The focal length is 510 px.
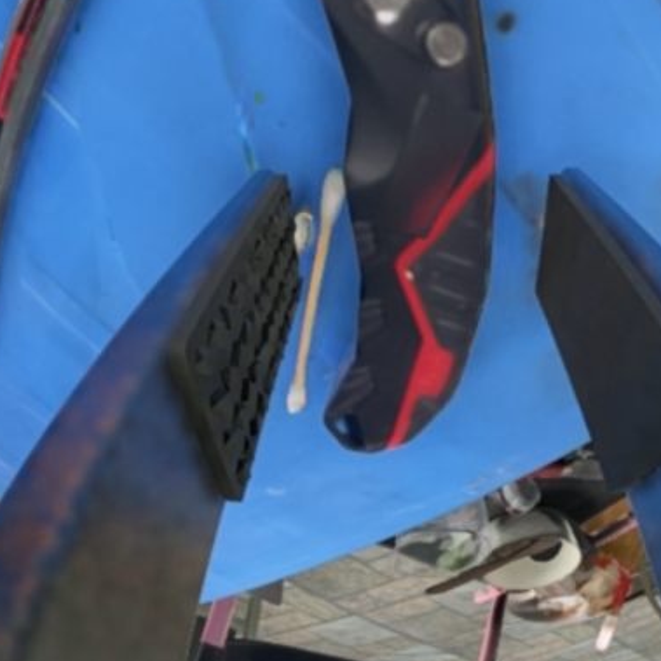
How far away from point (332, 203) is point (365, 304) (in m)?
0.024

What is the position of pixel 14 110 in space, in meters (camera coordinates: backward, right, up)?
(-0.092, -0.072, 0.047)

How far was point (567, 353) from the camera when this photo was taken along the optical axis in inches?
2.85

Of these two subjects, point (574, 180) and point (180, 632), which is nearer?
point (180, 632)

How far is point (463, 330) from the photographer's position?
0.303 feet

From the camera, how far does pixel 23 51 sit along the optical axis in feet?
0.273

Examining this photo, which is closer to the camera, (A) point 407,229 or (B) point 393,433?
(A) point 407,229

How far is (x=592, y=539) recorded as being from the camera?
0.496m

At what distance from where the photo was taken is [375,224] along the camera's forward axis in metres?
0.088

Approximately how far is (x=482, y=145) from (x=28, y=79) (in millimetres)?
94

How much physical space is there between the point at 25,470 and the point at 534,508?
0.548m

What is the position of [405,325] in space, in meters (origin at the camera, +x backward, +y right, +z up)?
(-0.097, 0.014, 0.001)

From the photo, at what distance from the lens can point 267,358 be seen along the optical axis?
0.244 feet

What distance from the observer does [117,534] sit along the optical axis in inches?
1.40

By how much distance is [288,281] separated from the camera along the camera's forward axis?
8.6 centimetres

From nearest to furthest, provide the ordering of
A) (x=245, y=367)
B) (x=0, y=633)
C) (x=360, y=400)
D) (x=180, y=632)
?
1. (x=0, y=633)
2. (x=180, y=632)
3. (x=245, y=367)
4. (x=360, y=400)
